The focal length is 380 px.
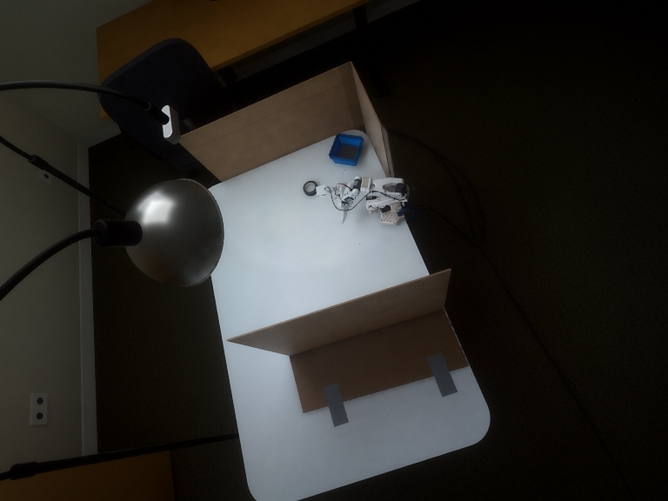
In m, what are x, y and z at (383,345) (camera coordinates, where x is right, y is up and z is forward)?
(0.157, -0.304, 1.231)

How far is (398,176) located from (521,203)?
686mm

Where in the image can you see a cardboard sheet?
(370, 345)

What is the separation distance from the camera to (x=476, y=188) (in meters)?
2.15

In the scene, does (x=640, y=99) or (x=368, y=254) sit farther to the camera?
(x=640, y=99)

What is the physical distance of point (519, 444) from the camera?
1673mm

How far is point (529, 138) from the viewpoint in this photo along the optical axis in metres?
2.18

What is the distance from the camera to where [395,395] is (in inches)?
46.18

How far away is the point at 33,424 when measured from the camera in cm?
183.8

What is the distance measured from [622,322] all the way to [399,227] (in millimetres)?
1211

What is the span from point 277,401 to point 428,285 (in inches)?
26.36

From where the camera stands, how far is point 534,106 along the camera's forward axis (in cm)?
224.6

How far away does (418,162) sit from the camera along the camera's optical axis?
229.4 cm

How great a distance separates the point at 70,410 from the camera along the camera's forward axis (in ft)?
6.77

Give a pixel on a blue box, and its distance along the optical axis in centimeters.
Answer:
[345, 143], 154.8 centimeters

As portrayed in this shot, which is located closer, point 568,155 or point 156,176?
point 568,155

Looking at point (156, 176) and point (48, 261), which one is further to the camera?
point (156, 176)

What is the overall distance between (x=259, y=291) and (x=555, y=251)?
4.859ft

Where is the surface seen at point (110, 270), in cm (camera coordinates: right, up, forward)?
(-147.4, -13.5, 254.4)
